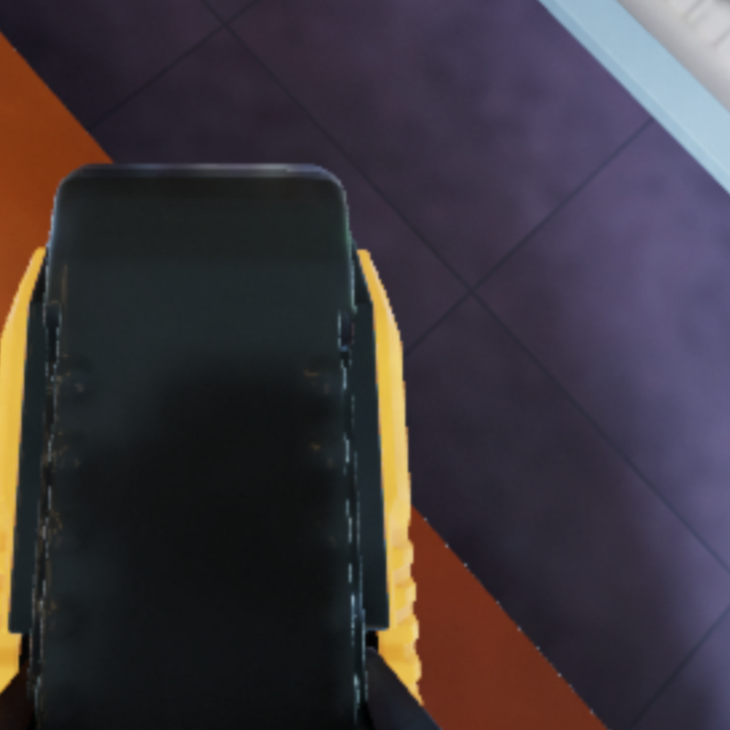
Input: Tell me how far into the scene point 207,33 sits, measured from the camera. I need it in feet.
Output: about 4.3 ft
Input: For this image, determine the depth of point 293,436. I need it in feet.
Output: about 0.3 ft
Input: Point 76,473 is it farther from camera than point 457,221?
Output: nope
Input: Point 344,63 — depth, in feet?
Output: about 4.5 ft
